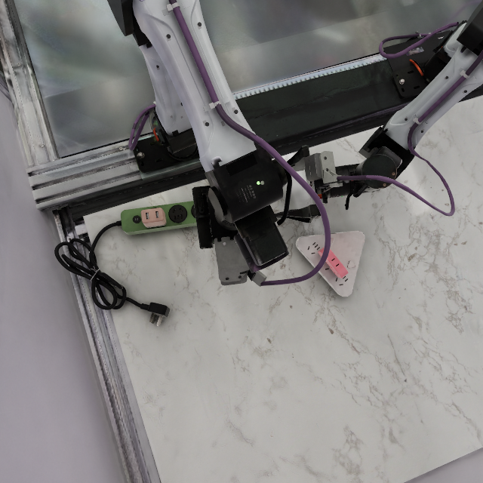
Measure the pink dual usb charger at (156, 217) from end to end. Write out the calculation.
Actual size ~ 4.4 cm
Endpoints: (142, 219), (165, 216)
Size in pixels = sqrt((165 - 142)**2 + (219 - 216)**2) = 23 px
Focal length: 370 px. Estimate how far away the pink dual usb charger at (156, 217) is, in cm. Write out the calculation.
Distance from the camera = focal length * actual size / size in pixels = 370 * 4.4 / 23 = 70.8 cm
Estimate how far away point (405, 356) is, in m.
0.77
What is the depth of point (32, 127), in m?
0.77
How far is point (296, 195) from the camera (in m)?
0.80
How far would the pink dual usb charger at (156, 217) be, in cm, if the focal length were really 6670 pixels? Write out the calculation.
Distance from the camera = focal length * actual size / size in pixels = 6670 * 4.4 / 23 = 1276.0 cm
